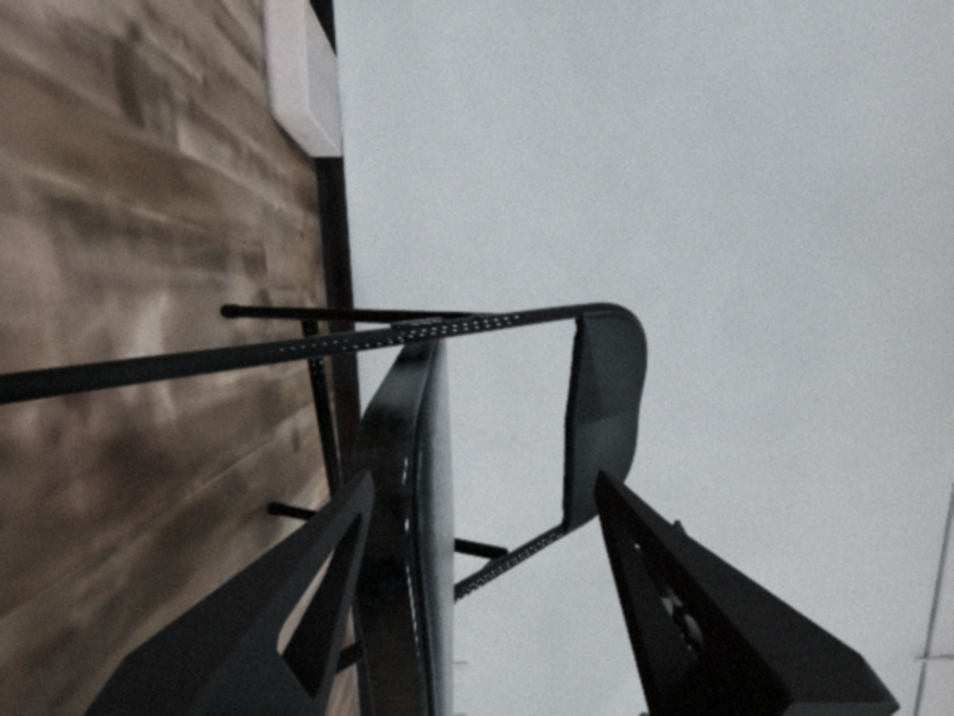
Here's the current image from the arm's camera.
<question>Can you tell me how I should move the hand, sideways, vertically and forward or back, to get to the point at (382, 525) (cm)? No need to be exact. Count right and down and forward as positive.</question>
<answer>[-6, 7, 3]</answer>
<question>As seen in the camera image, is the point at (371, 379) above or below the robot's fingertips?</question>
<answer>above</answer>
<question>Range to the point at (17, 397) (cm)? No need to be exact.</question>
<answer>23</answer>
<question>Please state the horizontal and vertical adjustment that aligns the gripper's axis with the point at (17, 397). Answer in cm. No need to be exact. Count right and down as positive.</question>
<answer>[-32, 3]</answer>
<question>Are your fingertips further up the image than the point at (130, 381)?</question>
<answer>no</answer>
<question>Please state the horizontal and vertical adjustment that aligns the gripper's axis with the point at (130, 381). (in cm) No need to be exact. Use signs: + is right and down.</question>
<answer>[-28, 4]</answer>
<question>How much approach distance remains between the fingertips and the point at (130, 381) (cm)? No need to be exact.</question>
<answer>13</answer>
